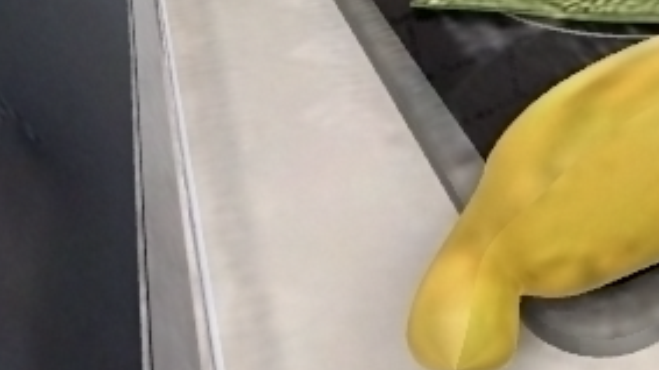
> From the camera's point of view, is the point at column 627, row 94 or the point at column 476, row 171 farther away?
the point at column 476, row 171
> Work out how far the point at column 557, row 247 is from the camera's viewpoint.
about 6.9 centimeters
> What distance separates the point at column 571, row 157 from the camera?
about 6.6 centimeters
> camera distance: the point at column 68, row 238 less than the point at column 238, row 317?
no
> Estimate the distance between the camera and the point at column 40, row 24.
about 45.9 centimeters
> how far is it the point at column 476, row 171 to the point at column 571, row 157
about 3.9 centimeters
